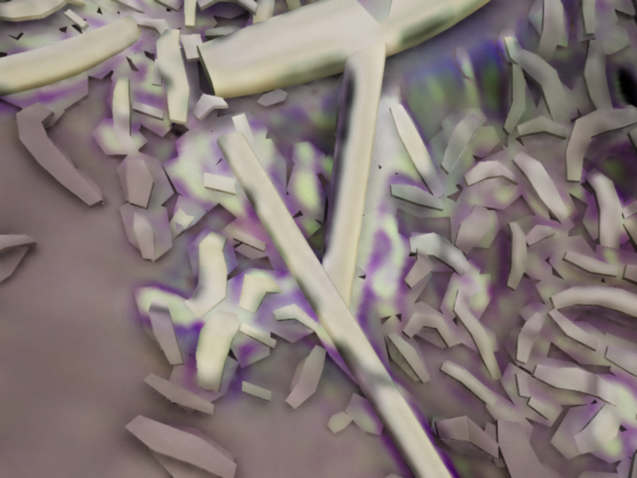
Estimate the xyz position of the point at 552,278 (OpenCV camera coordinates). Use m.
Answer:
(0.064, 0.011, 0.166)

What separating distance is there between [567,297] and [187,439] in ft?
0.345

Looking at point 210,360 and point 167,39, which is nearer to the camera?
point 210,360

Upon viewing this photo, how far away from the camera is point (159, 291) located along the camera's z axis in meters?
0.128

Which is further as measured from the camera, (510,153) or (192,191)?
(510,153)

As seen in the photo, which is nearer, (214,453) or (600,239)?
(214,453)

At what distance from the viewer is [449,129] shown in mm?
172

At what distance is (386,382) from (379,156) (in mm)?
61

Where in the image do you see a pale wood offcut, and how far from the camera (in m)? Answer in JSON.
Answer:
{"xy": [242, 70], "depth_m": 0.155}

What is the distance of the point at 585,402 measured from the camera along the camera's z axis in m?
0.150

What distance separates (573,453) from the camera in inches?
5.62

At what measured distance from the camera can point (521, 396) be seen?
145 mm

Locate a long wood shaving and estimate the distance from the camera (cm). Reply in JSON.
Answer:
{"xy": [31, 82], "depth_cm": 14.3}

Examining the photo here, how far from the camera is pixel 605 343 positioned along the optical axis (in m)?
0.158

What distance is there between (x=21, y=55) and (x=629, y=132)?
0.162 m

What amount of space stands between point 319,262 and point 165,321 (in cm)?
4.0

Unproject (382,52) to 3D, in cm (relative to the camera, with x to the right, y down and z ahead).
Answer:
(1.7, -5.0, 16.2)

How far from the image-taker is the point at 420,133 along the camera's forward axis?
16.8 centimetres

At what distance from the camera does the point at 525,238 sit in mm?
164
